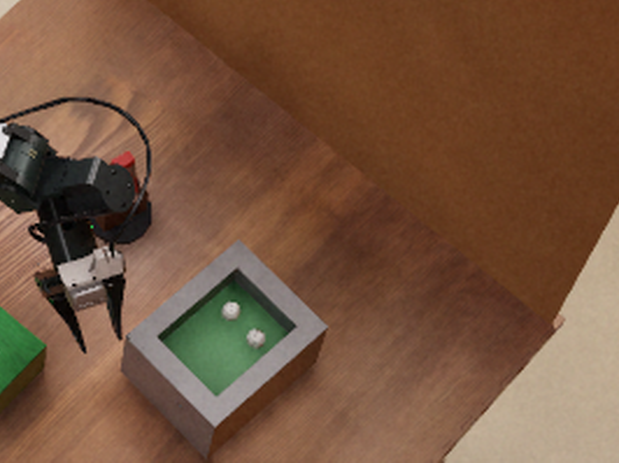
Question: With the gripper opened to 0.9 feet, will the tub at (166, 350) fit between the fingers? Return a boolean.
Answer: true

